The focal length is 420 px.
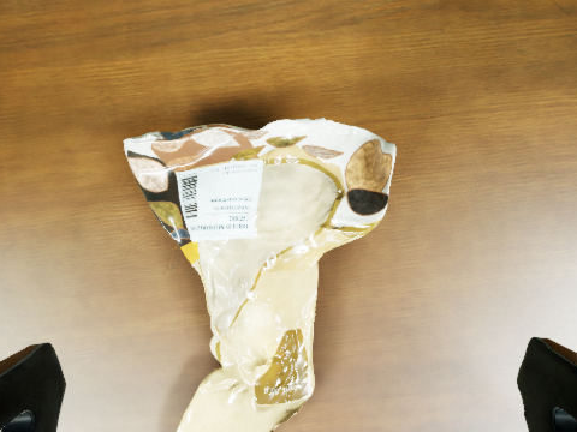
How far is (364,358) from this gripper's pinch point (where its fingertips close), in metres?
0.163

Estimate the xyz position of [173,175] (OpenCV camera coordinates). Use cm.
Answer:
(-5.9, -2.1, 21.9)

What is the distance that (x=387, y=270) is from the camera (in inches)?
9.75

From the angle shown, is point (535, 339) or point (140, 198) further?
point (140, 198)

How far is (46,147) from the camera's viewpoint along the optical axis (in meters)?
0.258

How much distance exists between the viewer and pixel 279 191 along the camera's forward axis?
0.668 feet

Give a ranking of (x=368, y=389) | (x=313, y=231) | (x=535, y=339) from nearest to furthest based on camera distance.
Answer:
(x=535, y=339) → (x=313, y=231) → (x=368, y=389)

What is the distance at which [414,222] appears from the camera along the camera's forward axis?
0.248 meters

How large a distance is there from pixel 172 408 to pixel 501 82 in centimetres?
28.0

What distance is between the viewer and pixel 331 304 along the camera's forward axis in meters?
0.248

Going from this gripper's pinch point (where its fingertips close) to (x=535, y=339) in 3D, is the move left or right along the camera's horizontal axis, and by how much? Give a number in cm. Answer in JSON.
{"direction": "right", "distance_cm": 5.3}

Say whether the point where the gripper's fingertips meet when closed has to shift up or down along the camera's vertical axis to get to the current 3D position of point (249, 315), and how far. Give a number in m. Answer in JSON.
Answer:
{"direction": "down", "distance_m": 0.019}

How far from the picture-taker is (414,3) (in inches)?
9.95

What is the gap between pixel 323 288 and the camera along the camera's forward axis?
24.9 centimetres

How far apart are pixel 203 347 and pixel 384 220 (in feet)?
0.434

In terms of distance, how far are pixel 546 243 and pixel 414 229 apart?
8.0cm

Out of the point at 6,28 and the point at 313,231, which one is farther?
the point at 6,28

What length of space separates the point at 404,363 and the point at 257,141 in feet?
0.511

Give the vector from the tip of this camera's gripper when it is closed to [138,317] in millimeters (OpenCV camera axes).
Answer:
(-90, 27, 154)

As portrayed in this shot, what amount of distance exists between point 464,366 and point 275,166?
0.164 metres

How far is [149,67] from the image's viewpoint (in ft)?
0.845

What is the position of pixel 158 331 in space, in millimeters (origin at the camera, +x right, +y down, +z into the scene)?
(-78, 69, 252)

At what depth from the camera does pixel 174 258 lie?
0.253 metres

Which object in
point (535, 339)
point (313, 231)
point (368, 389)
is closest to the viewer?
point (535, 339)

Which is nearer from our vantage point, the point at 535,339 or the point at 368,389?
the point at 535,339

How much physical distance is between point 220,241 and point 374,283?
10.0 cm

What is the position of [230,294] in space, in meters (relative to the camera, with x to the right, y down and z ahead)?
(-0.029, 0.040, 0.210)
